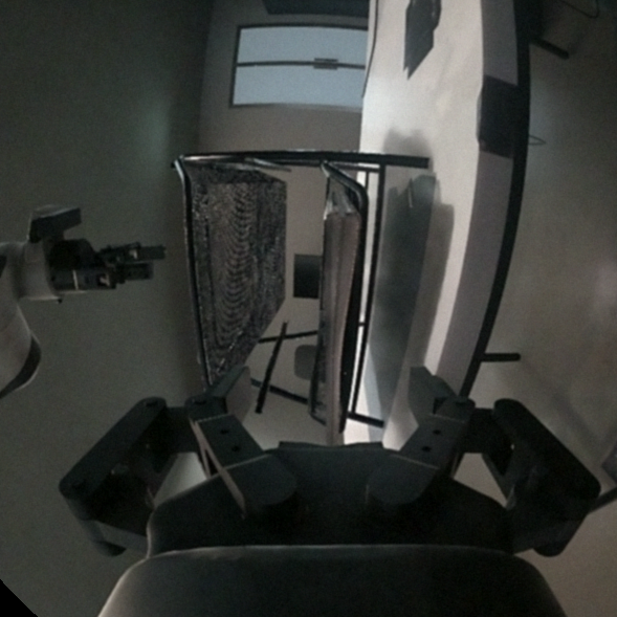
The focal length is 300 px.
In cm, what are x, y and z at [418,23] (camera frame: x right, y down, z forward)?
(11.2, -30.2, 20.5)

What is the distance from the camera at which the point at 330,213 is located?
17.3cm

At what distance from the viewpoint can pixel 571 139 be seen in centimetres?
63.6

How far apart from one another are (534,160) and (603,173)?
1.307 ft

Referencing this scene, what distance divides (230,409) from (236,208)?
0.756 ft

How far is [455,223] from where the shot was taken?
6.81 inches

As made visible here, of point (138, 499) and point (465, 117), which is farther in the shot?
point (465, 117)

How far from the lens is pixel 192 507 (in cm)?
5.6

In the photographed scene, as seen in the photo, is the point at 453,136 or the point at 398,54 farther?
the point at 398,54

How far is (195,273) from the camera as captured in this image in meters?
0.220

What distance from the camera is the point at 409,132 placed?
27.8cm

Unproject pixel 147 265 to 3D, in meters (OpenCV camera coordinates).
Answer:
(-0.196, -0.049, 0.330)

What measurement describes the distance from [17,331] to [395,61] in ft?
2.121

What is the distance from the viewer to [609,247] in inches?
21.68

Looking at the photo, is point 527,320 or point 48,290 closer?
point 48,290

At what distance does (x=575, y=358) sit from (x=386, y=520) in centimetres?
105.8

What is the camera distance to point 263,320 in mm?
448
